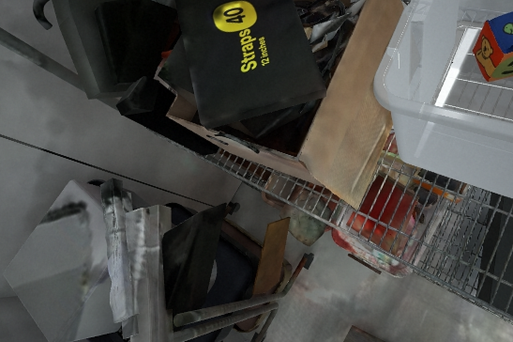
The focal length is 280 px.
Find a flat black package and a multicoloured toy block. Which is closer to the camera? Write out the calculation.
Flat black package: pixel (243, 7), depth ≈ 39.7 cm
Multicoloured toy block: pixel (493, 54), depth ≈ 46.6 cm
Comparison: 39.7 < 46.6
Answer: flat black package
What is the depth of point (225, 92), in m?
0.361
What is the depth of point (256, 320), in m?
1.041
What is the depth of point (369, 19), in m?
0.411
